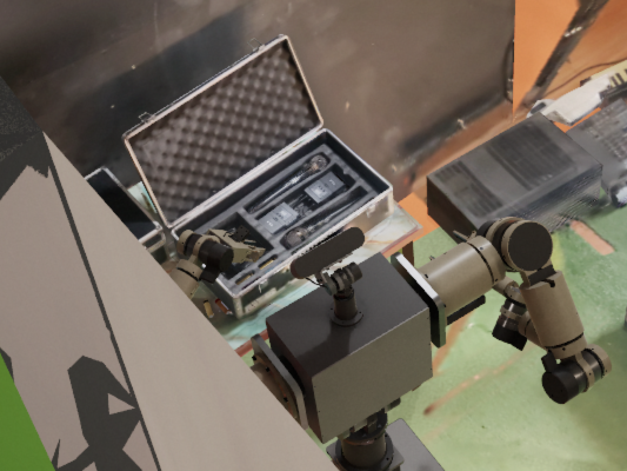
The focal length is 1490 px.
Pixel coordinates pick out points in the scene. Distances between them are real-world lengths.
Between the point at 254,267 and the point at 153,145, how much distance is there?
0.389m

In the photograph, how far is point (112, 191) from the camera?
3.770 m

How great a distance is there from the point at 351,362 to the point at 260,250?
678 millimetres

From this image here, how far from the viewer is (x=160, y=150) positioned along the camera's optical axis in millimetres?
3642

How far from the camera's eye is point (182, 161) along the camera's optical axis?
368.5 centimetres

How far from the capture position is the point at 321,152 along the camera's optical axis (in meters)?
3.885

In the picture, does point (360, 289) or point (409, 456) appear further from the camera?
point (409, 456)

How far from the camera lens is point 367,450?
337.6cm

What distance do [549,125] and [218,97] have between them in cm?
142.6

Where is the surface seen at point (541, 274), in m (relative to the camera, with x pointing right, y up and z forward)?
(0.481, -0.083, 3.151)

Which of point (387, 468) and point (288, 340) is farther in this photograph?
point (387, 468)

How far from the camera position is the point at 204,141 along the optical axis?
3700 millimetres

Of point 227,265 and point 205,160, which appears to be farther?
point 205,160

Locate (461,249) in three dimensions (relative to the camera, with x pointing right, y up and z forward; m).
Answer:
(0.313, -0.029, 3.158)

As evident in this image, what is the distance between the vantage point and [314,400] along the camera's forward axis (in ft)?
9.876

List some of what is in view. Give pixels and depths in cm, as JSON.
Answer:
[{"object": "open microphone case", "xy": [239, 127], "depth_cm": 374.5}, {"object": "black microphone", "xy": [306, 172], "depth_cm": 385.1}, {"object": "grey bodypack", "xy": [285, 219], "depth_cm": 377.1}]

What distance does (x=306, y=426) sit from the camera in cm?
306.0

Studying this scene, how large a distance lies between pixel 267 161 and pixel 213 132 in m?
0.178
